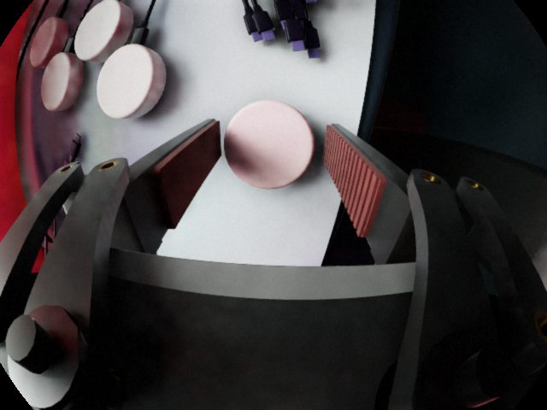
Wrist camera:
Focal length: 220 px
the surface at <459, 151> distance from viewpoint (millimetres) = 263
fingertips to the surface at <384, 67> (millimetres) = 90
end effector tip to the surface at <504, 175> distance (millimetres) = 312
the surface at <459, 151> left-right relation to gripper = right
